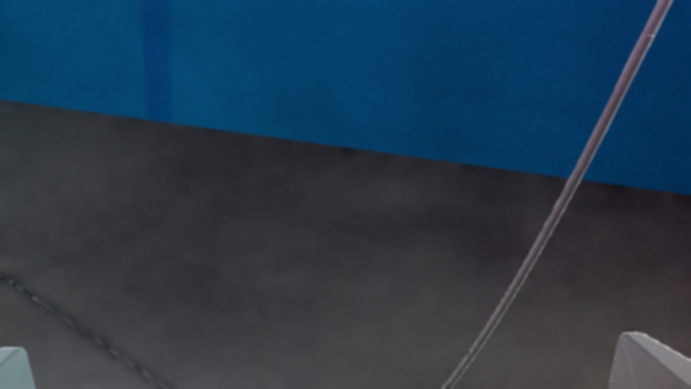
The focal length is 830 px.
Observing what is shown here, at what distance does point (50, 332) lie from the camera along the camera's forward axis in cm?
98.4

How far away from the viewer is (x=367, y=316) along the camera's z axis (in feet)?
3.338

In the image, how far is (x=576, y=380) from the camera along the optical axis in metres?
0.975

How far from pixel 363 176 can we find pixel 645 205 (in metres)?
0.392

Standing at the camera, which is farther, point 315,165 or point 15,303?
point 315,165

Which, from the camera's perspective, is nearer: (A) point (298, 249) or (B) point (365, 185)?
(A) point (298, 249)

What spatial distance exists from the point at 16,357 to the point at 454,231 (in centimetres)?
101.7

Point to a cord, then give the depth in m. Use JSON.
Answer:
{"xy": [644, 42], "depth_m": 0.320}

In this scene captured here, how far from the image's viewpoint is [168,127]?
1.205 meters

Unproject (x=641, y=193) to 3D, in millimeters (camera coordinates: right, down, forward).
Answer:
(415, -1, 1164)

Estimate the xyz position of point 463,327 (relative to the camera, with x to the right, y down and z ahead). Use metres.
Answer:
(0.144, 0.162, 1.014)

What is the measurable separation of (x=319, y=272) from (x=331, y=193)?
13.0 centimetres

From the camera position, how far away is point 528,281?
1061mm

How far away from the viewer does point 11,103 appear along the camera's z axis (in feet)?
4.009

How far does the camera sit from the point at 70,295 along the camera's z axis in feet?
3.341

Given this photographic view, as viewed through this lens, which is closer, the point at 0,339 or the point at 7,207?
the point at 0,339

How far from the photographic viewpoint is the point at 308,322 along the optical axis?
3.310ft

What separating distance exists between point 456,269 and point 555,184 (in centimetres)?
21.3
